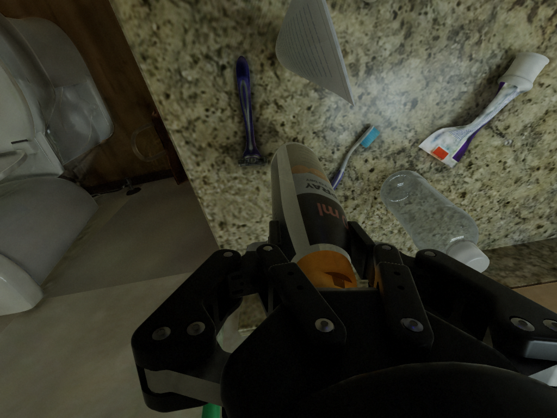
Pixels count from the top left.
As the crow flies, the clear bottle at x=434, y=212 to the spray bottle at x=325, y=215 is 170 mm.
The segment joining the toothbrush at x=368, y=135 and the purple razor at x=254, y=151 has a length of 144 mm.
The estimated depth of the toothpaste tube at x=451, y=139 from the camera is 322 mm.
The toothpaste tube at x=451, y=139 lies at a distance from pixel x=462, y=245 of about 157 mm.
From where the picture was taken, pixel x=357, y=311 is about 88 mm away.
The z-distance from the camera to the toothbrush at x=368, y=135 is 314 mm.
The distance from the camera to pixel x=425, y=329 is 72 mm.
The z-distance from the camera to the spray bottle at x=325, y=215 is 154 mm.
